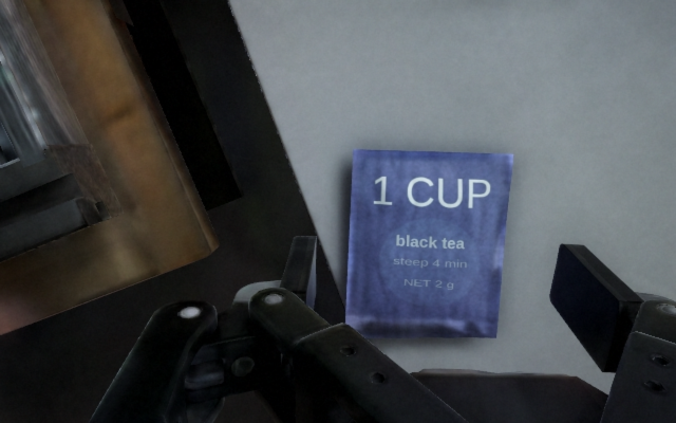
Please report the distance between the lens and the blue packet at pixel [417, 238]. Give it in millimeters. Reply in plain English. The blue packet at pixel [417, 238] sits about 196 mm away.
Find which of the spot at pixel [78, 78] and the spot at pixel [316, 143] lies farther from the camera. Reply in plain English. The spot at pixel [78, 78] is further away.
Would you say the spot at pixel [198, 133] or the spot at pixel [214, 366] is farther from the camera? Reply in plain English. The spot at pixel [198, 133] is further.
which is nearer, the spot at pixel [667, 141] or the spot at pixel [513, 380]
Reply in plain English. Going with the spot at pixel [513, 380].
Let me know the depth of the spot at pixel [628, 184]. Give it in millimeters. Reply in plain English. Roughly 198 mm.
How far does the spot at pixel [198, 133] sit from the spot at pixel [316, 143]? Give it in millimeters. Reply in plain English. My estimate is 754 mm.
